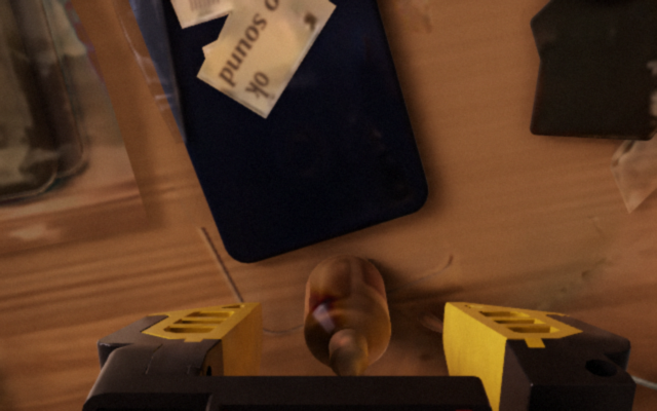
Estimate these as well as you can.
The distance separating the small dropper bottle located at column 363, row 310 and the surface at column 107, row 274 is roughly 9.1cm.
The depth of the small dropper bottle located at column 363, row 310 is 20.6cm.
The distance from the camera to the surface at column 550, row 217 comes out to 23.1cm.
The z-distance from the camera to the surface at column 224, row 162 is 22.0cm.
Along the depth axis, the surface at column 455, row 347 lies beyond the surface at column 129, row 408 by 7.0cm.
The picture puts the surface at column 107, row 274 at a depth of 23.8cm.
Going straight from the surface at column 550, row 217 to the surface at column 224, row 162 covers 10.7cm.
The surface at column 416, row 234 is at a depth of 23.3cm.
